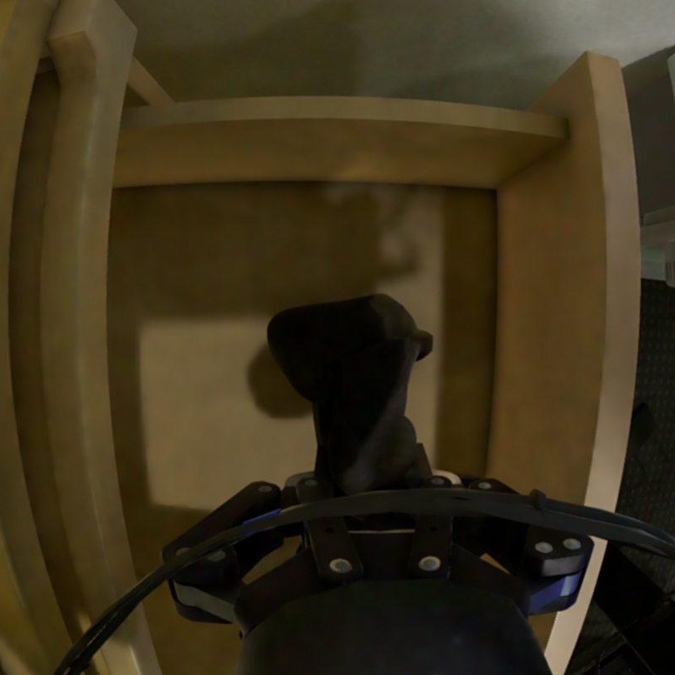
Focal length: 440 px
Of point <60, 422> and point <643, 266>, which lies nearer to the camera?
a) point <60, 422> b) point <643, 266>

a

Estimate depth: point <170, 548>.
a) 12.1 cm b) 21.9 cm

a

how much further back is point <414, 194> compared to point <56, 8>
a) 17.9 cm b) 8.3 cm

a

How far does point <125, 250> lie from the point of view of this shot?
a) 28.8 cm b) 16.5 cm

a

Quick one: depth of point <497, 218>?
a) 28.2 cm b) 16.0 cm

a

